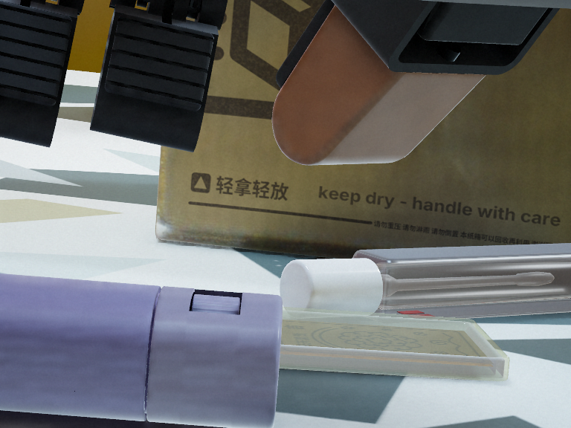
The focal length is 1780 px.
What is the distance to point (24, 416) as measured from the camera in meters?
0.344

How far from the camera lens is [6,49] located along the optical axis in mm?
374

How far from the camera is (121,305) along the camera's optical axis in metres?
0.338

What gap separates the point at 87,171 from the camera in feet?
2.358

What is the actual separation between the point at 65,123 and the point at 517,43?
60.2cm

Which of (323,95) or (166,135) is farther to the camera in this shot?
(166,135)

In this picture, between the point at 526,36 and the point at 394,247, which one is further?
the point at 394,247

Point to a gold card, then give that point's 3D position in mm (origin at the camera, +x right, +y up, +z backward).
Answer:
[381,339], at (22, -29, -412)

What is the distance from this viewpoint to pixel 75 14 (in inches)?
15.12

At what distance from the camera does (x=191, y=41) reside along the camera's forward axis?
1.249ft

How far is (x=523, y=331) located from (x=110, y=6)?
145mm

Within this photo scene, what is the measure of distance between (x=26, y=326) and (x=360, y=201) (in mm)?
230

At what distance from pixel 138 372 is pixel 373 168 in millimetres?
226

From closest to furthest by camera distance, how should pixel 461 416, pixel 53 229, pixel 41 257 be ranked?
pixel 461 416, pixel 41 257, pixel 53 229

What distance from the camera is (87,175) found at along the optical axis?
2.315ft

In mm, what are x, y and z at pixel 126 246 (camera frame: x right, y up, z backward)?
(-49, -10, -548)

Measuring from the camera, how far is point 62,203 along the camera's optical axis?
0.629m

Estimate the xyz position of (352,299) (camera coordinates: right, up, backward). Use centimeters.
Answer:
(1.7, -2.2, -45.1)
